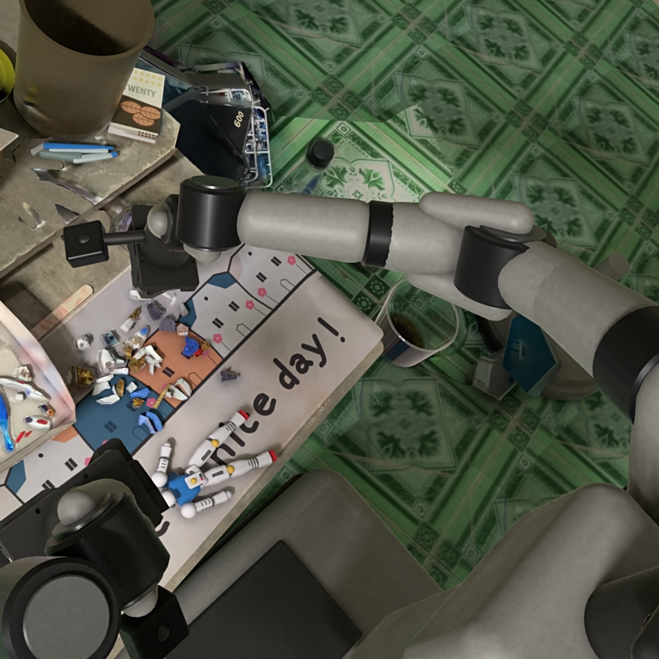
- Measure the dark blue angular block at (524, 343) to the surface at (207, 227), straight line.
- 31.9 inches.
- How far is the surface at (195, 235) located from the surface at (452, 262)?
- 9.6 inches.
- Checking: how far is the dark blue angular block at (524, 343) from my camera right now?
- 62.7 inches.
